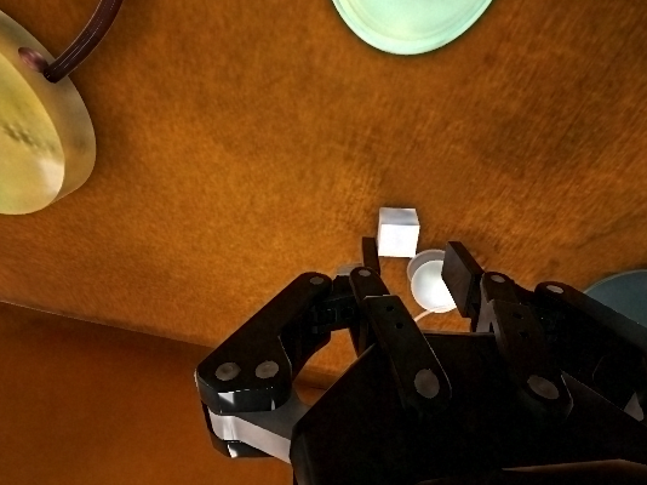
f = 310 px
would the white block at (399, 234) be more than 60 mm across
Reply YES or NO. NO
